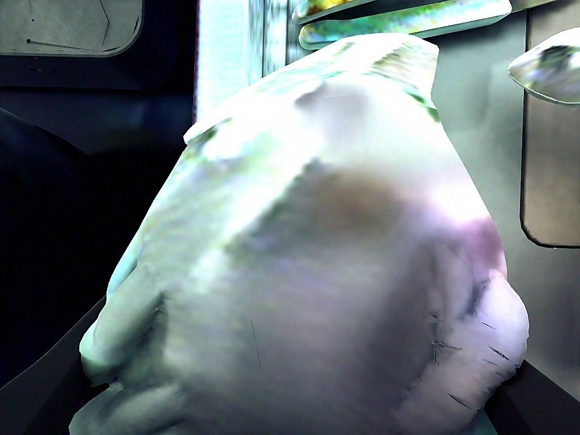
Tell me if point (59, 55) is farther away than point (334, 117). -> yes
For this photo, is point (291, 64) or point (223, 357) closer to the camera? -> point (223, 357)
Has point (218, 288) got more than 8.3 centimetres of space between it and the camera? -> yes
Of point (319, 285) and point (578, 126), which has the smaller depth? -> point (319, 285)
what's the real distance point (578, 126) to point (59, 55) -> 61 centimetres
